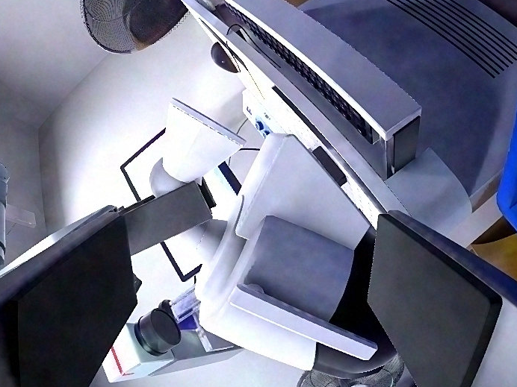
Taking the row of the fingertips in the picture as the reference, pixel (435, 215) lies above it.
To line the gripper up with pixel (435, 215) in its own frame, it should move 23.1 centimeters right and 5.4 centimeters down.
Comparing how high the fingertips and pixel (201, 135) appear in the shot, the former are lower.
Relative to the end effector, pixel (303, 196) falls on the right.
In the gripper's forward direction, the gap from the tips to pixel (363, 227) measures 11.9 centimeters.
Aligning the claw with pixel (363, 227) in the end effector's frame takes 7.5 centimeters right and 2.5 centimeters down.
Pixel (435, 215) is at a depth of 36.5 centimeters.
